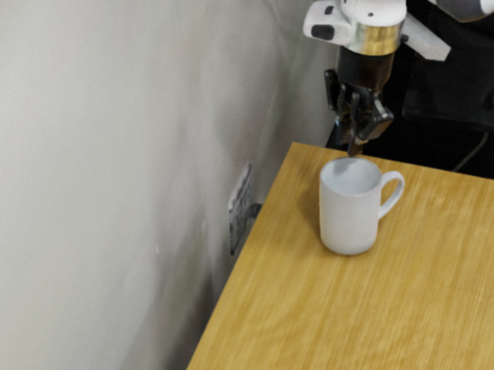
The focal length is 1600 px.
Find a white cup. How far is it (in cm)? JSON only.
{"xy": [355, 214], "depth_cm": 228.4}
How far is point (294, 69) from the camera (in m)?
3.17
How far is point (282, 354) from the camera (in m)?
2.20
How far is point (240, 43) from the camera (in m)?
2.73
